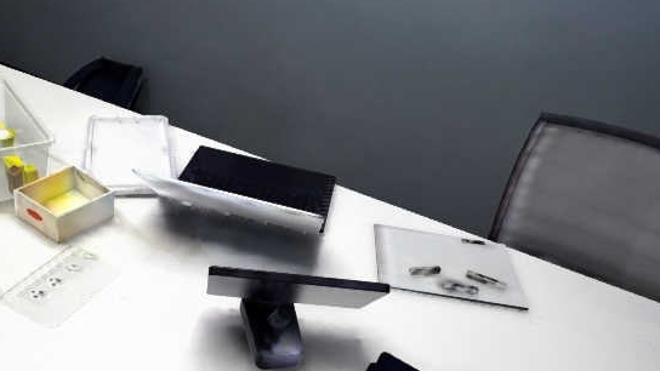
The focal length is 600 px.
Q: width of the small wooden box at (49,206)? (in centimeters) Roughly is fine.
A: 16 centimeters
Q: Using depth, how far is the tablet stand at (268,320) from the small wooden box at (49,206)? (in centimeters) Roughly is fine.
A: 51 centimeters
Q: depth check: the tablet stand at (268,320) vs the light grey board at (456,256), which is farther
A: the light grey board
